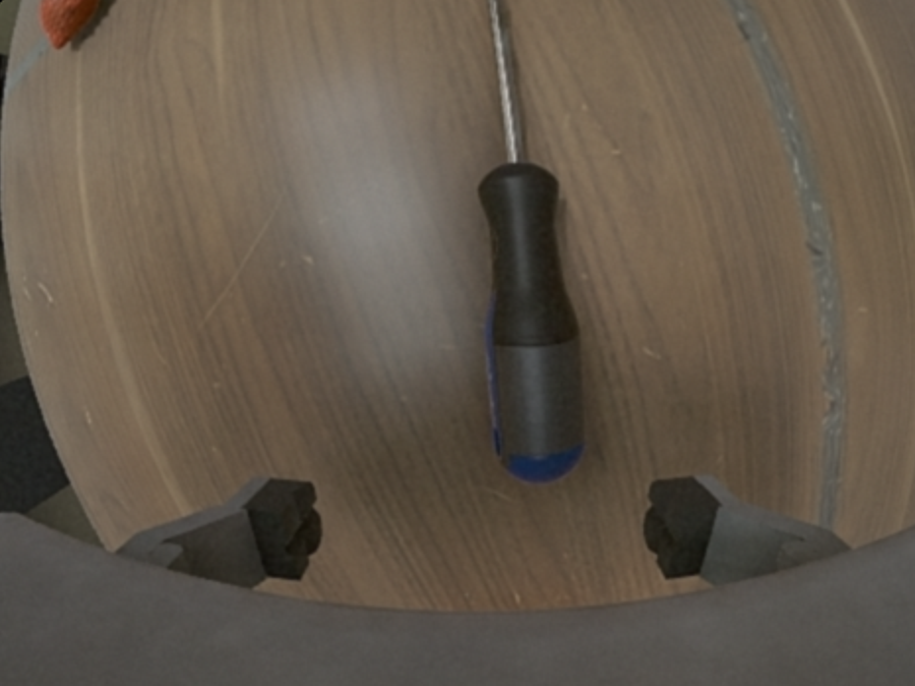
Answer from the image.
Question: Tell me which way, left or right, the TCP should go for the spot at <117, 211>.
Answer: Relative to my fingers, the spot at <117, 211> is on my left.

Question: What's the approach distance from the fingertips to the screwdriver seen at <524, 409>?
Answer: The along-axis distance from the fingertips to the screwdriver seen at <524, 409> works out to 4.6cm.

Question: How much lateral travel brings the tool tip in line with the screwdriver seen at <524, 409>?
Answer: In the left-right direction, the screwdriver seen at <524, 409> is displaced from the claw by 1.4cm to the right.

